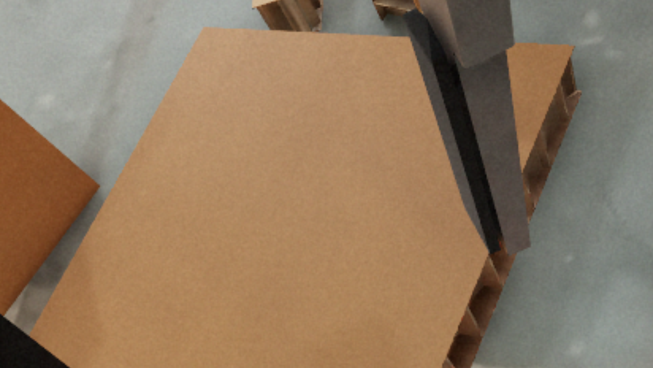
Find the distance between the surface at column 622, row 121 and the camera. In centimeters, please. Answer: 29
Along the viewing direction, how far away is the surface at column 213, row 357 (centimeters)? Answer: 27
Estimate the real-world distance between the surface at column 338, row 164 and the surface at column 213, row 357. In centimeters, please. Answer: 9
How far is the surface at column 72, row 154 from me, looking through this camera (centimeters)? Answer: 41
